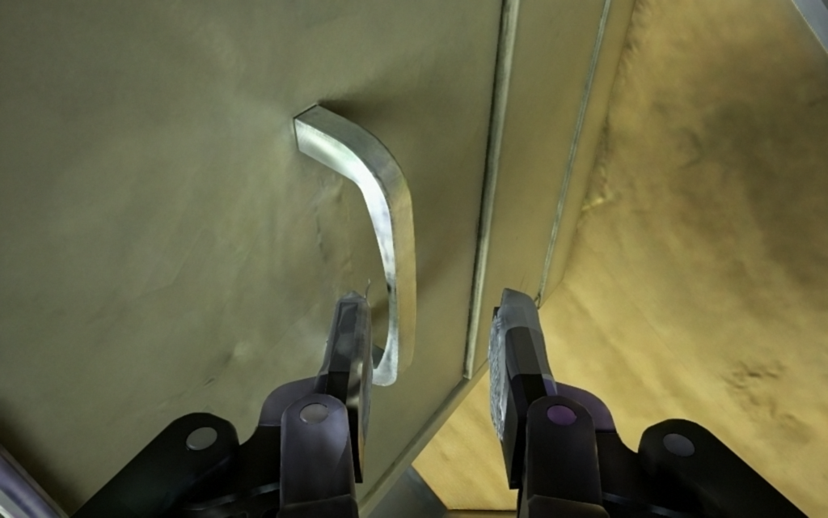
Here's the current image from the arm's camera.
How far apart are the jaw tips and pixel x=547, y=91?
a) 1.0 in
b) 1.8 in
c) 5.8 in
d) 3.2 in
c
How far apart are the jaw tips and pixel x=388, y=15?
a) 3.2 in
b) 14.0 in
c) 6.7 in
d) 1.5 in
a
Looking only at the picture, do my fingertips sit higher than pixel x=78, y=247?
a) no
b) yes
a
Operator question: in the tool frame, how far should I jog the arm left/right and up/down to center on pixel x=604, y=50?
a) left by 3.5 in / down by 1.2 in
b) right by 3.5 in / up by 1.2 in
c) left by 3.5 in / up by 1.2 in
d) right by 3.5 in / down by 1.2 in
b
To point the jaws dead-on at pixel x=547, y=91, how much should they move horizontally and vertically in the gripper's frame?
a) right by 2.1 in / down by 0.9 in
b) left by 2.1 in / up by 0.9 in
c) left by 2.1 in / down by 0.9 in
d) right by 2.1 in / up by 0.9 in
d
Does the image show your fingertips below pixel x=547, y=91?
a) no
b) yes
b
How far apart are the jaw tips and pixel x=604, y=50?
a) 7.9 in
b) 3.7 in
a
